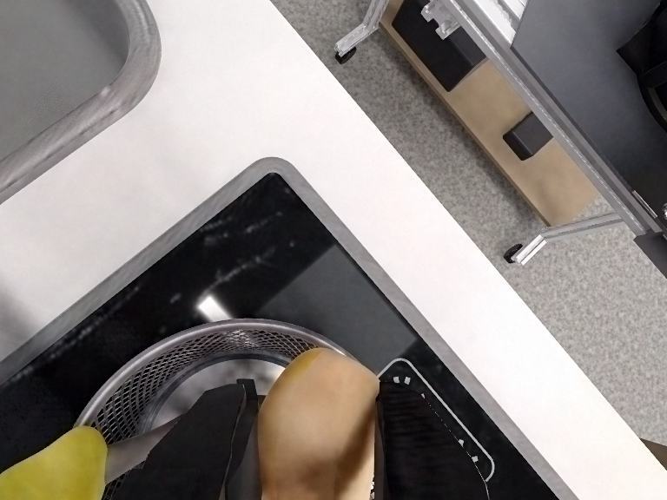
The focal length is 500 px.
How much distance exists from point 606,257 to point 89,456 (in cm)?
107.4

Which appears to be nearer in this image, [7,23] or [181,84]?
[181,84]

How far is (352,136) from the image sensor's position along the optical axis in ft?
0.77

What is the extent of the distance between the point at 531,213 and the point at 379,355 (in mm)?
873

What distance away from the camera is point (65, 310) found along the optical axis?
0.660 ft

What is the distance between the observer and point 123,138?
21.5 cm

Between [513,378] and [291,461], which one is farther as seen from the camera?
[513,378]

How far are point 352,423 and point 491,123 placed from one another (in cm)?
89.3

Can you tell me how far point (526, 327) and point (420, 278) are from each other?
5.7 centimetres

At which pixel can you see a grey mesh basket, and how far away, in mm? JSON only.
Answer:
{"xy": [174, 397], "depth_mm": 201}

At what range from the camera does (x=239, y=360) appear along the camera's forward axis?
0.679ft

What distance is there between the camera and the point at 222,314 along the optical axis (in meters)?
0.21

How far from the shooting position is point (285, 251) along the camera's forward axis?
0.714 ft

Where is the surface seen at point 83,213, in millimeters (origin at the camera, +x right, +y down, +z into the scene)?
(-103, -15, 209)

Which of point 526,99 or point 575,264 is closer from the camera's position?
point 526,99

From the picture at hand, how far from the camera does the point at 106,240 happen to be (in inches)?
8.23

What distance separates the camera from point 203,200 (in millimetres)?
218

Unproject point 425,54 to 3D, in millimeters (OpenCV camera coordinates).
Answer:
(159, -337, 870)
